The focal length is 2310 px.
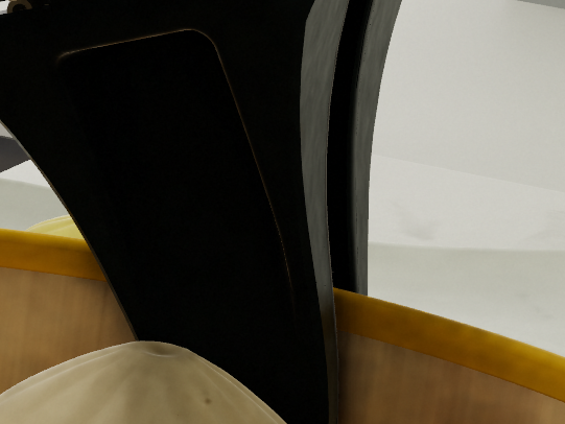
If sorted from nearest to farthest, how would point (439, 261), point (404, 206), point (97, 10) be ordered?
1. point (97, 10)
2. point (439, 261)
3. point (404, 206)

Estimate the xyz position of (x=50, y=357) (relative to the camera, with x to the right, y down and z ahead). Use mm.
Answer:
(-35, 22, 351)

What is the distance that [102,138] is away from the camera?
33.0 centimetres

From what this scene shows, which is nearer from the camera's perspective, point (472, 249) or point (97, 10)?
point (97, 10)

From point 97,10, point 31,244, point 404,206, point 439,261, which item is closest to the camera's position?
point 97,10

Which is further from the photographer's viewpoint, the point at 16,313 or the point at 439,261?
the point at 439,261

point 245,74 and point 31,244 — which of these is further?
point 31,244

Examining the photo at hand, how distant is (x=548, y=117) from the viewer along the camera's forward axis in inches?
41.31

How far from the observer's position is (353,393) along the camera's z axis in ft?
1.12

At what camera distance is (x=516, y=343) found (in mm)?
326

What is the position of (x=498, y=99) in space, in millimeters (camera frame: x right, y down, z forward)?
(100, -52, 1076)

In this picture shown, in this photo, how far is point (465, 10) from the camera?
1.37 metres

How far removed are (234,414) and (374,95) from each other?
7.9 centimetres

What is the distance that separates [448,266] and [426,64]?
1.654 feet

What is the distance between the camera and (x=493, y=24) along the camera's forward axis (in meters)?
1.33

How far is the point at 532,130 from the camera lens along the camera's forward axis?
3.318ft

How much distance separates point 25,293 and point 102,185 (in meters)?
0.03

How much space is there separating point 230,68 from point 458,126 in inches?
26.99

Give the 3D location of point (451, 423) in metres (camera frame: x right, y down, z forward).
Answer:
(0.024, 0.030, 0.333)

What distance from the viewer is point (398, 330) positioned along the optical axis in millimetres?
336

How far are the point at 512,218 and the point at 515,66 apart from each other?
1.263 ft

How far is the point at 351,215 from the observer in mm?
345
